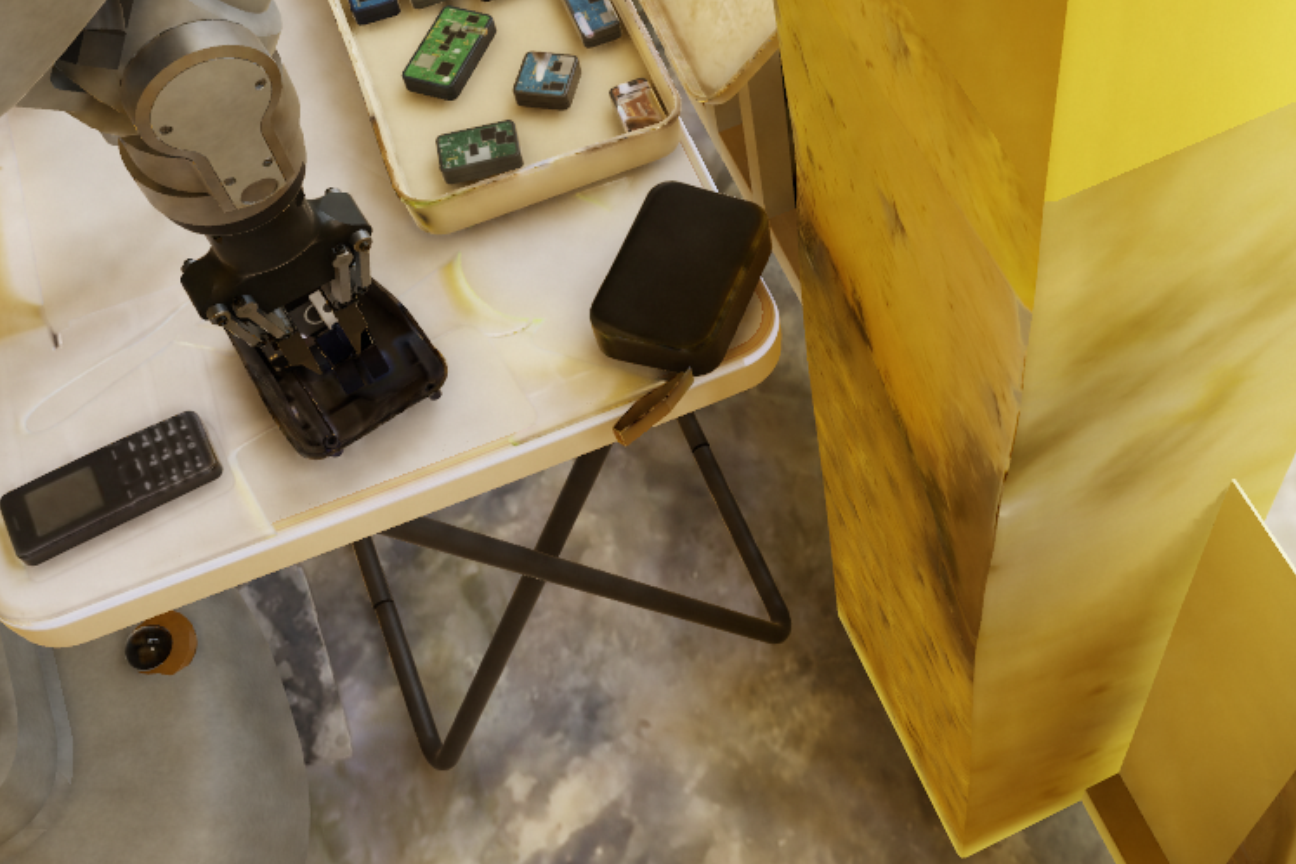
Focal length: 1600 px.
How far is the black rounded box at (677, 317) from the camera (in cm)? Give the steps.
True size ≈ 8.6 cm
Edges: (603, 281), (730, 344)
Apparent size = √((730 - 603)² + (344 - 281)²) = 142 px
Depth = focal length · true size / apparent size = 1600 · 8.6 / 142 = 96.9 cm
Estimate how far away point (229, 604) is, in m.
1.52
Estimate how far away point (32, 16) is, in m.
0.53
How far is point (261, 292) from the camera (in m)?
0.80
